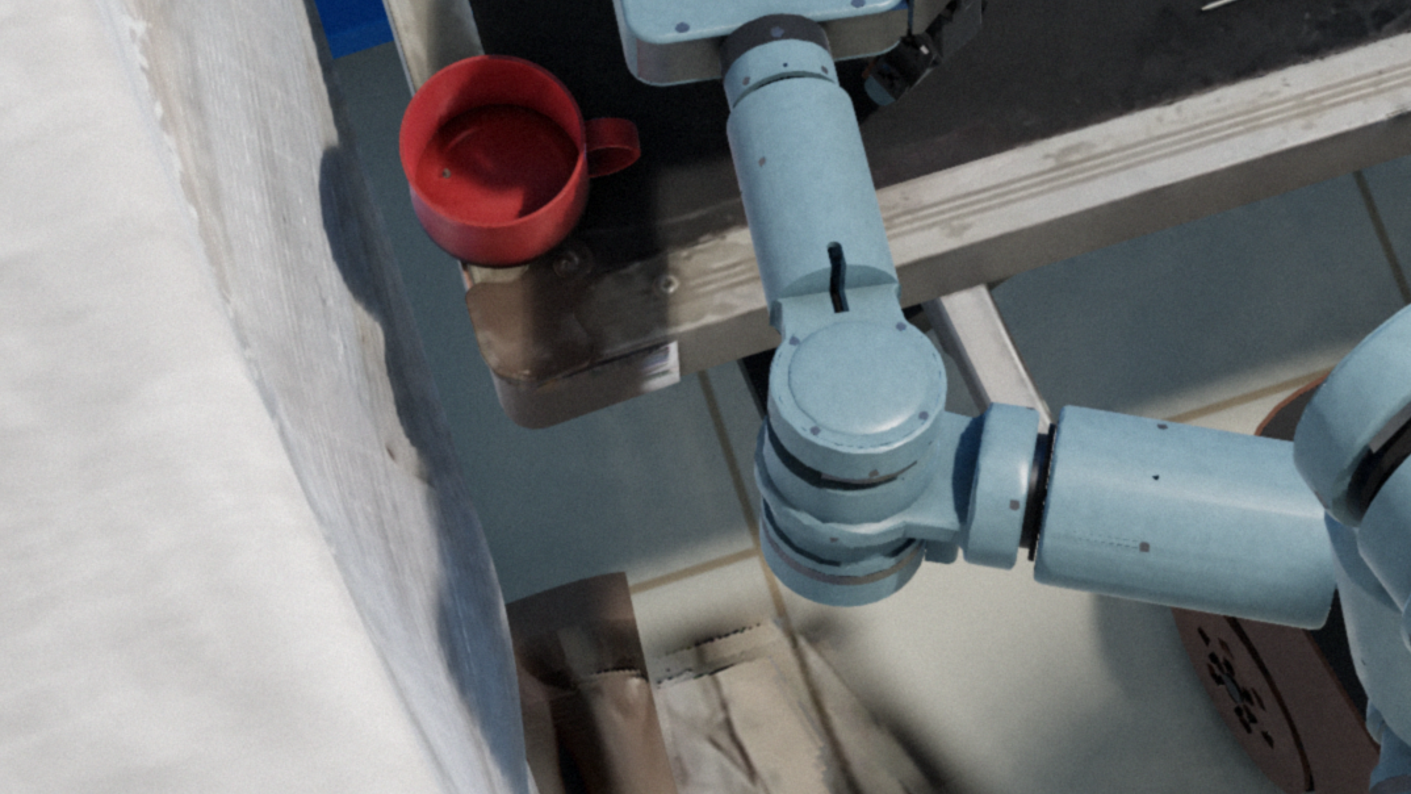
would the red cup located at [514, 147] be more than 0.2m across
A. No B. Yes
A

